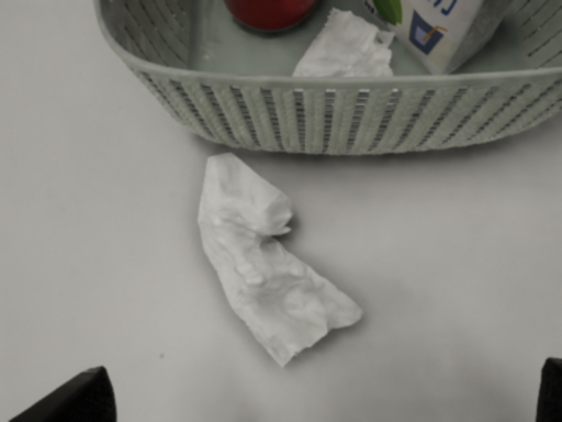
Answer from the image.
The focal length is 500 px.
From where the picture was taken, the spot at pixel (441, 139) is about 22 centimetres away.
The spot at pixel (150, 284) appears at a camera distance of 25 centimetres.
A straight line from the white crumpled tissue at (229, 204) to the spot at pixel (150, 284) would be 6 centimetres long.
